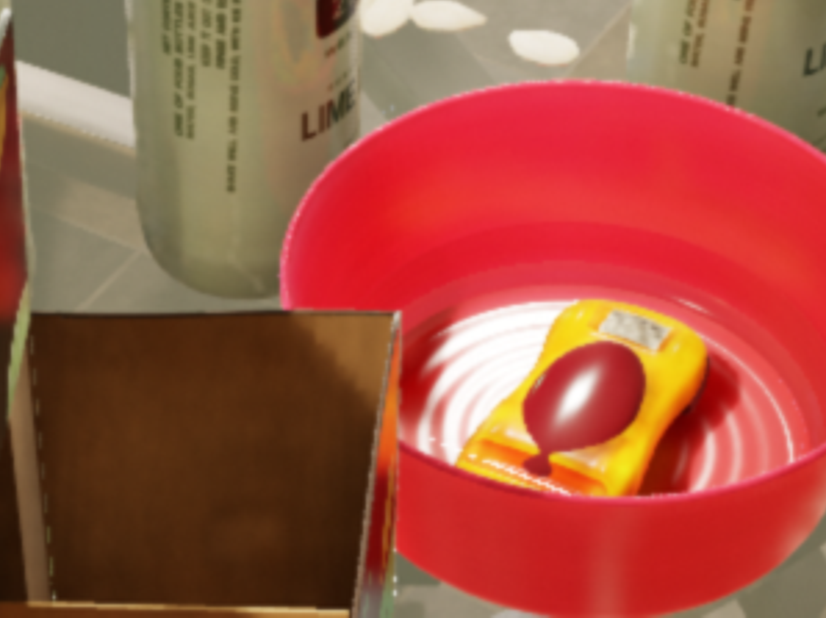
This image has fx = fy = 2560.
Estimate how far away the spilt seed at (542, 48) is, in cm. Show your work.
Physical span ≈ 1.6 cm
Edge pixels: (512, 48), (578, 48)
Span in the image = 578 − 512 = 66 px
Distance = focal length × physical span ÷ span in the image = 2560 × 1.6 ÷ 66 = 62.1 cm
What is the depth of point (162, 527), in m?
0.412
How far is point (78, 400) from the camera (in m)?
0.394
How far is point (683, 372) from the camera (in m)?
0.508
